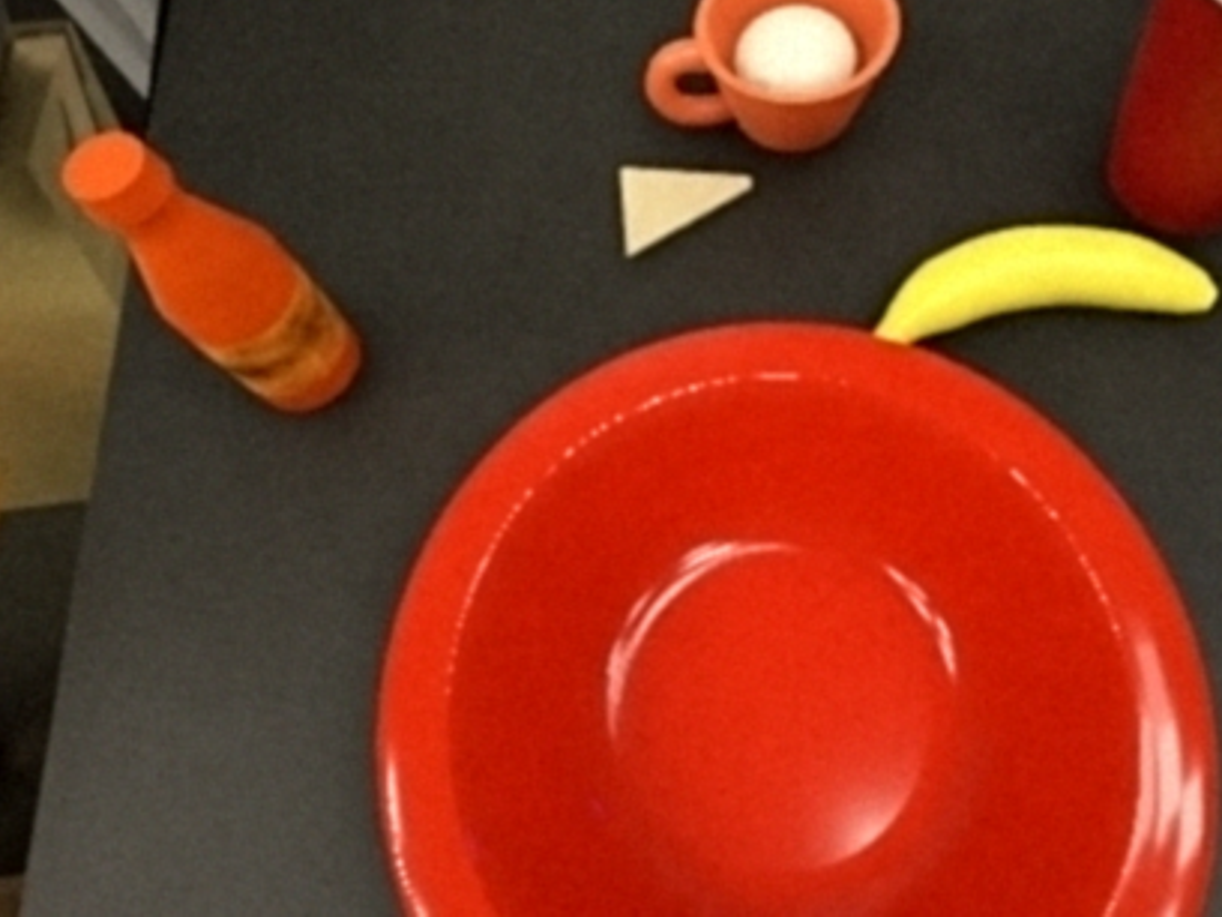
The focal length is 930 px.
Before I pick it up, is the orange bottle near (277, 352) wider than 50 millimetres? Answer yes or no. No.
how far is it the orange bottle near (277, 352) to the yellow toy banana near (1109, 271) 237 millimetres.
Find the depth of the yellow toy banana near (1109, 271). 267 millimetres.
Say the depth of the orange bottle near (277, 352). 258 millimetres.
